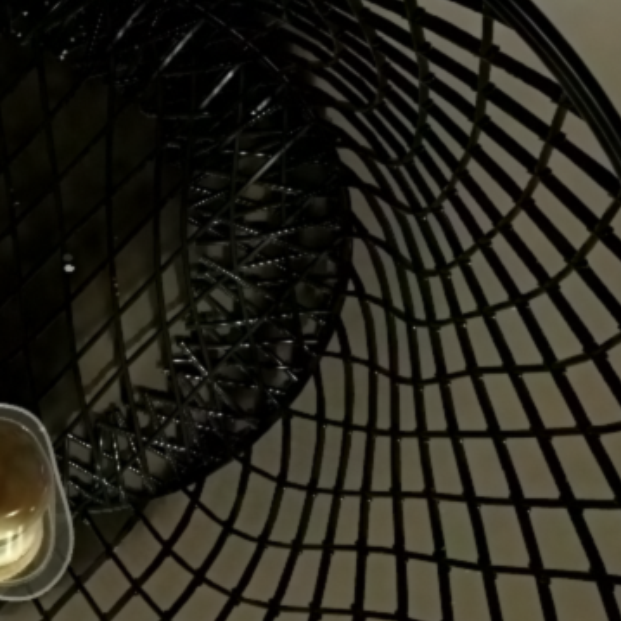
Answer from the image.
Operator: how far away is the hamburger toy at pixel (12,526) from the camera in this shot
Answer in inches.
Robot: 9.7
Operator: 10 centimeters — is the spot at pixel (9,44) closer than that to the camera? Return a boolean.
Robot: false
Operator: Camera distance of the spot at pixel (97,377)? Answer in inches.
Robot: 10.8
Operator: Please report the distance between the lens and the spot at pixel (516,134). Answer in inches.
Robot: 10.5
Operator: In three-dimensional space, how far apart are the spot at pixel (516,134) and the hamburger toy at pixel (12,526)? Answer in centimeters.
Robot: 11.2
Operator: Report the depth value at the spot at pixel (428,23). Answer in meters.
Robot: 0.164
